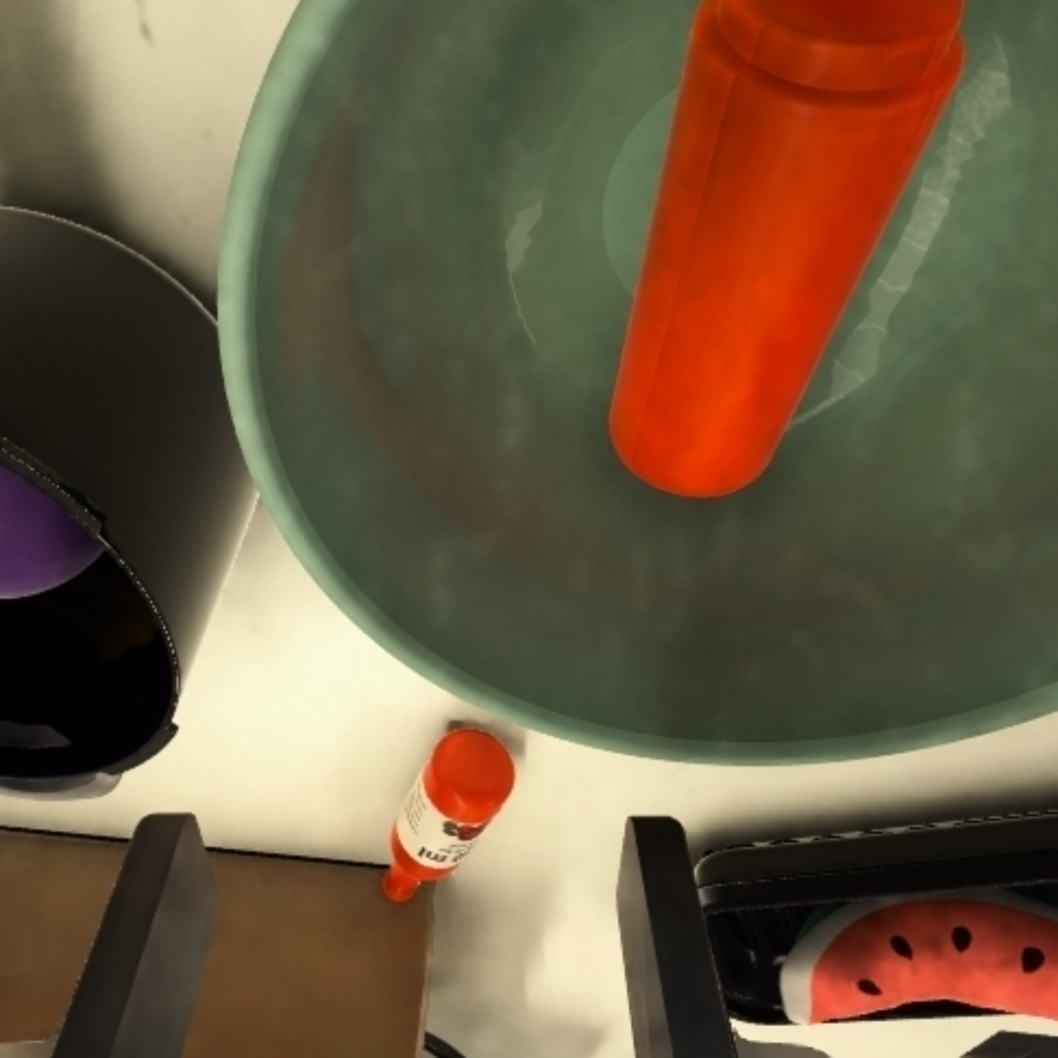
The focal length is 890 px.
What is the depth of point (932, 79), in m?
0.112
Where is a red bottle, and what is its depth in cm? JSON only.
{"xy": [843, 109], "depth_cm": 11.0}
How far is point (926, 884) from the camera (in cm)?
32.6
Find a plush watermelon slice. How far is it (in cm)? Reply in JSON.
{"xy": [1052, 961], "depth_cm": 33.3}
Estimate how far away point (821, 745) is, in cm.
17.8
